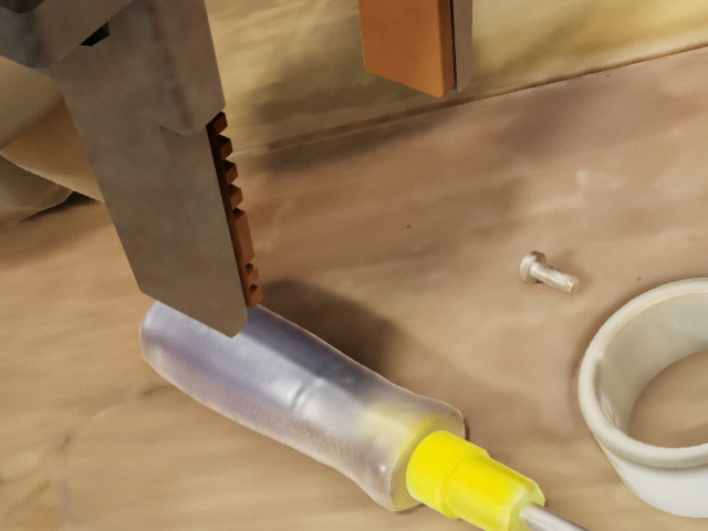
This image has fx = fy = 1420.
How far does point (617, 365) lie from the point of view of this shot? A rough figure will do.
26 centimeters.
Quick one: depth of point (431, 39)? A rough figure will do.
20 centimeters.
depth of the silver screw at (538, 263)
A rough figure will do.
29 centimeters.
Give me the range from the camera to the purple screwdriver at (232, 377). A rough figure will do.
29 centimeters.
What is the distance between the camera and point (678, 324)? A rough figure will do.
26 centimeters.
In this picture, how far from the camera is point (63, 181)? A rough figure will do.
36 centimeters.
